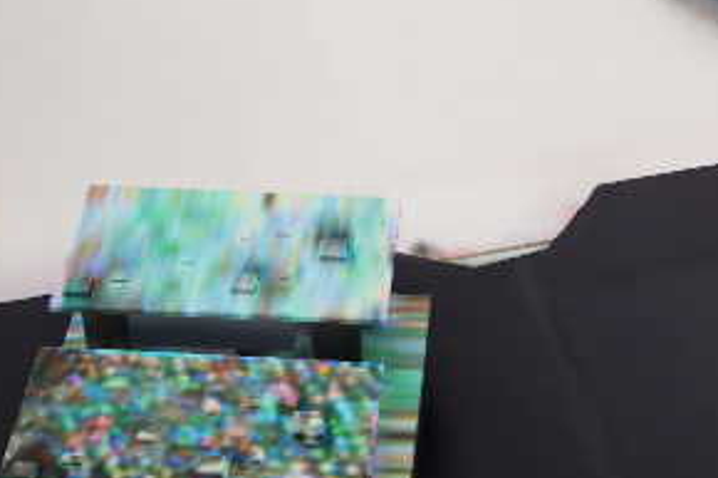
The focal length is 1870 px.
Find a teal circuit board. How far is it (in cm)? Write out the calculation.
Position in the image: (318, 251)
Edges: (62, 264), (390, 280)
Span in pixels = sqrt((390 - 62)^2 + (280 - 264)^2) = 328 px
Actual span ≈ 6.1 cm
Depth = focal length * actual span / span in pixels = 1870 * 6.1 / 328 = 34.8 cm
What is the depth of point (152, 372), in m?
0.329
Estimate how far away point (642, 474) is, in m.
0.374
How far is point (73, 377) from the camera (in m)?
0.327
